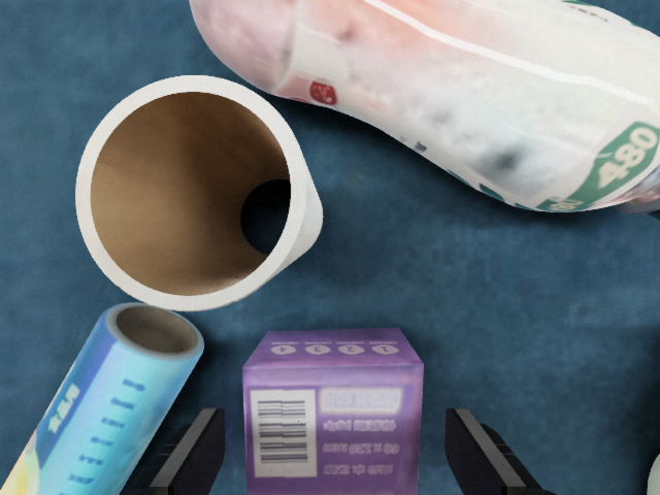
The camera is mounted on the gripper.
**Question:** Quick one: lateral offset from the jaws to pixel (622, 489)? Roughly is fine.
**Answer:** 0.16 meters right

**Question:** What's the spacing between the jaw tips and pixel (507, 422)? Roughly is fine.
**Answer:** 0.10 meters

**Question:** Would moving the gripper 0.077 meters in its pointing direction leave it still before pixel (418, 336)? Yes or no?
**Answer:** No

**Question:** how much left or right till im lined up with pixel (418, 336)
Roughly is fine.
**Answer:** 0.04 meters right

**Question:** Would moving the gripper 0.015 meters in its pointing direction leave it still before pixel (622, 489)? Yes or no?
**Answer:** Yes

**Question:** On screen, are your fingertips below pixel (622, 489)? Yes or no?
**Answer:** No

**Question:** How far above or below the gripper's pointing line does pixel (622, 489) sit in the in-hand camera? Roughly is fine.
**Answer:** 0.06 meters down

